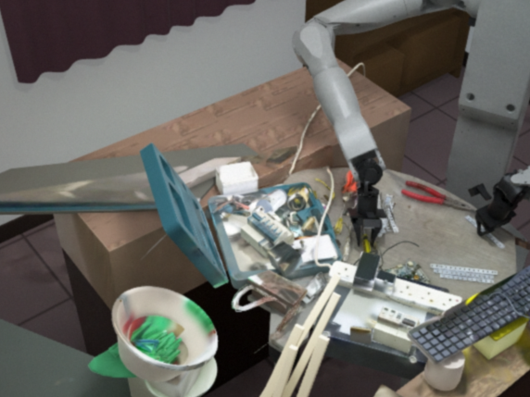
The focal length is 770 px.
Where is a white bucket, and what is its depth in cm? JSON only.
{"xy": [142, 321], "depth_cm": 199.0}
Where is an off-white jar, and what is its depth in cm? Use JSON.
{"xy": [447, 369], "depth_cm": 166.4}
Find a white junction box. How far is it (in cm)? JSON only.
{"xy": [227, 178], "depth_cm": 228.3}
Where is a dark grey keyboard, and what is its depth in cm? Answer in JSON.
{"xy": [468, 316], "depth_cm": 174.3}
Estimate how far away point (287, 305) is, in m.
1.984
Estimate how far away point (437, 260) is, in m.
2.185
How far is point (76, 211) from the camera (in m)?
2.260
